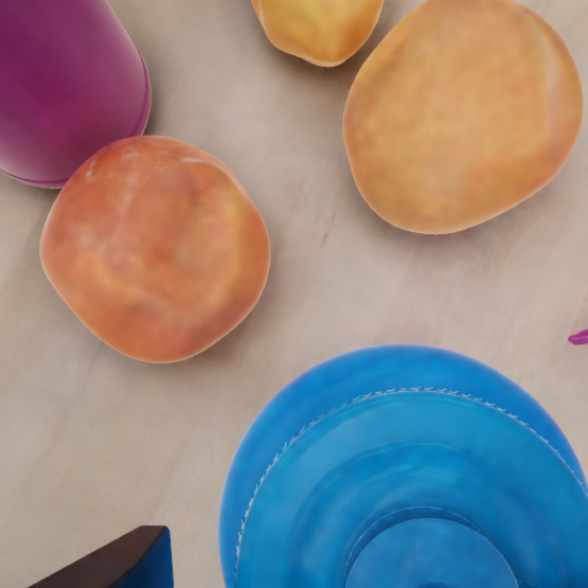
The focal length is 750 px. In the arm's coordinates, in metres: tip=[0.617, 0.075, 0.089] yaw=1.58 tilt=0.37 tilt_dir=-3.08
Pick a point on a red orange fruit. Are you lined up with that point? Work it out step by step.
Red orange fruit: pixel (158, 236)
Where the gripper would land: (393, 494)
Gap right in the picture ~ -0.070 m
Gap up in the picture ~ 0.078 m
Picture right, in the arm's axes = (cos(yaw), sin(yaw)) = (cos(1.58), sin(1.58)) = (-0.009, 1.000)
Picture up, in the arm's axes = (-sin(yaw), cos(yaw)) = (-1.000, -0.009)
Move = gap right * picture right + gap up * picture up = -0.070 * (-0.009, 1.000) + 0.078 * (-1.000, -0.009) = (-0.077, -0.071) m
New position = tip + move = (0.617, 0.075) + (-0.077, -0.071) = (0.540, 0.004) m
Distance to move = sqrt((-0.077)**2 + (-0.071)**2) = 0.105 m
Lined up (within 0.02 m)? 0.105 >= 0.02, so no
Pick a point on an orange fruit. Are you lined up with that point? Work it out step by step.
Orange fruit: pixel (493, 140)
Where the gripper would land: (393, 494)
Gap right in the picture ~ 0.029 m
Gap up in the picture ~ 0.105 m
Picture right, in the arm's axes = (cos(yaw), sin(yaw)) = (cos(1.58), sin(1.58)) = (-0.009, 1.000)
Picture up, in the arm's axes = (-sin(yaw), cos(yaw)) = (-1.000, -0.009)
Move = gap right * picture right + gap up * picture up = 0.029 * (-0.009, 1.000) + 0.105 * (-1.000, -0.009) = (-0.105, 0.028) m
New position = tip + move = (0.617, 0.075) + (-0.105, 0.028) = (0.512, 0.103) m
Distance to move = sqrt((-0.105)**2 + 0.028**2) = 0.109 m
Lined up (within 0.02 m)? 0.109 >= 0.02, so no
